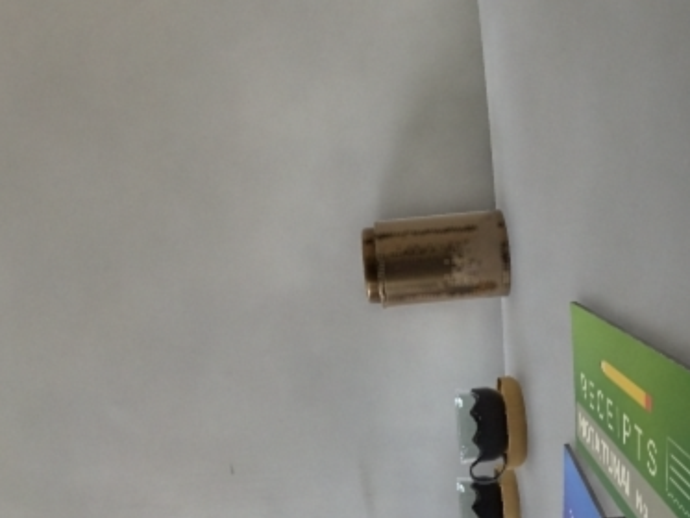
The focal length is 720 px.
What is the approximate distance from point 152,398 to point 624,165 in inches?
26.62

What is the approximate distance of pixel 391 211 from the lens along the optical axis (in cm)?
76.3

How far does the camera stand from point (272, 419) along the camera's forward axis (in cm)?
83.2

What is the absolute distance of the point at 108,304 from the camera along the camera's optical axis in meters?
0.811

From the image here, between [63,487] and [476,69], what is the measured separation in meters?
0.731

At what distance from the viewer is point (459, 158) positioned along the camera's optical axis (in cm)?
74.4

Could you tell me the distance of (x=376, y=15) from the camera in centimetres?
71.4

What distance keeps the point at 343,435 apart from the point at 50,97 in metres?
0.517

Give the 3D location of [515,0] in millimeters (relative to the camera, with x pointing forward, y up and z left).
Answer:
(503, 193, -124)

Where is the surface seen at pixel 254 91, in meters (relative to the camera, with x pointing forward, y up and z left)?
(0.741, 0.176, 0.095)

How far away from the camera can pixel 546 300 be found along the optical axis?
51.3 centimetres

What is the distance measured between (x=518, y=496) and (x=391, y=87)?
45.2 cm

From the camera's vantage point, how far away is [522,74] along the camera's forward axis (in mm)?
515

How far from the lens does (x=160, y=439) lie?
33.46 inches
